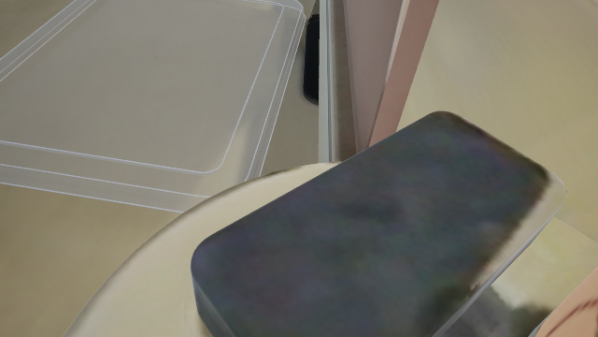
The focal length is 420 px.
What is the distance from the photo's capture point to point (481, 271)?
0.10 m

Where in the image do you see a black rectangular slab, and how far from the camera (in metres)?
(429,248), 0.104 metres

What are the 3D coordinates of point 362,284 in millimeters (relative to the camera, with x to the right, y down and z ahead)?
(14, 26, 95)

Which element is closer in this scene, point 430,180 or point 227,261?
point 227,261

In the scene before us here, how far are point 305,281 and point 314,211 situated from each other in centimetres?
2.1

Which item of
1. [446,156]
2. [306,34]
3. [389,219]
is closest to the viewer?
[389,219]

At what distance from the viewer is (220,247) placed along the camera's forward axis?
0.10 metres

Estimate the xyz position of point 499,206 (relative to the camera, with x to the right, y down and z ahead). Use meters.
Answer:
(0.056, 0.011, 0.116)

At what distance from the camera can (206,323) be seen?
10.4 centimetres

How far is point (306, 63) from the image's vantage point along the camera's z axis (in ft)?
1.62

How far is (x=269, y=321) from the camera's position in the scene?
86 millimetres

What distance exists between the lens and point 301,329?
86 millimetres

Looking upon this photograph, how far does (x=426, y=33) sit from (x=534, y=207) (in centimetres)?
6.2

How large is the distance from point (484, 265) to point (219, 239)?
0.06 m

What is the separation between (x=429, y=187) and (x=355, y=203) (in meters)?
0.02

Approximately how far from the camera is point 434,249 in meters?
0.10

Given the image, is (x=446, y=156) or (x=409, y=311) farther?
(x=446, y=156)

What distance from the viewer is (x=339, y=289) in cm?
9.3
